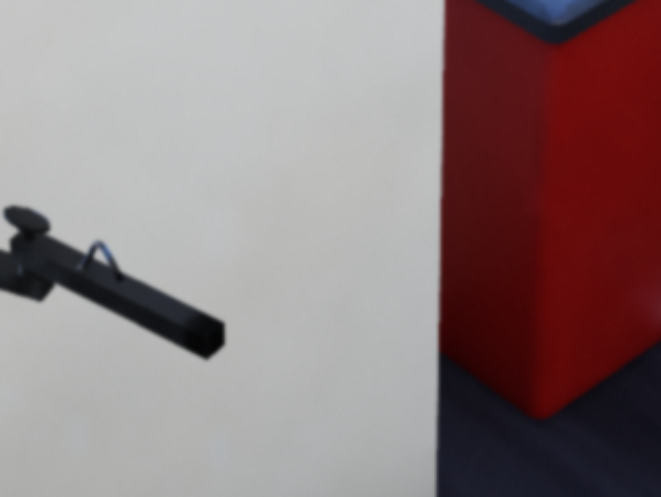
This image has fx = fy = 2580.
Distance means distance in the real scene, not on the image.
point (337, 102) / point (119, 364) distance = 0.4 metres
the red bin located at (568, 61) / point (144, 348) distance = 0.8 metres
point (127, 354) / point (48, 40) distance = 0.4 metres
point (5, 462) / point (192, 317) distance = 0.9 metres
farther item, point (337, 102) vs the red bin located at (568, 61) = the red bin located at (568, 61)
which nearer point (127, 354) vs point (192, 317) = point (192, 317)
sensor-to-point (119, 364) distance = 2.6 metres
